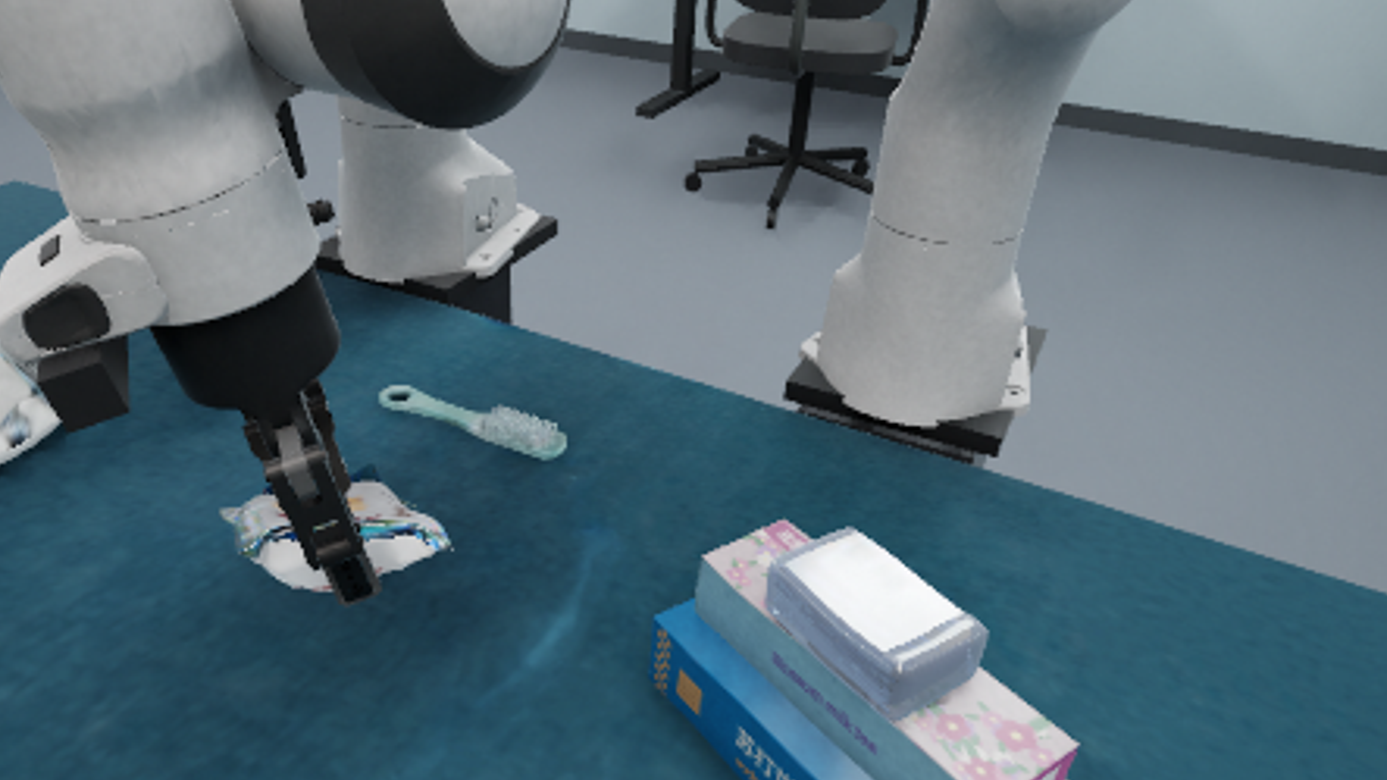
Input: How long do you think the translucent plastic container at (x=893, y=665) is? Report lengths in mm. Leave out the unit.
Output: 95
Input: how wide the translucent plastic container at (x=893, y=665) is? Report lengths in mm. Leave out the unit.
Output: 60
Input: Estimate the camera's range to the light green brush at (x=518, y=436). Report lengths in mm. Leave out the unit.
Output: 772
Input: Judging from the image, how far is the translucent plastic container at (x=893, y=665) from the light green brush at (x=518, y=436)? Report lengths in mm. Leave out the unit.
Output: 400
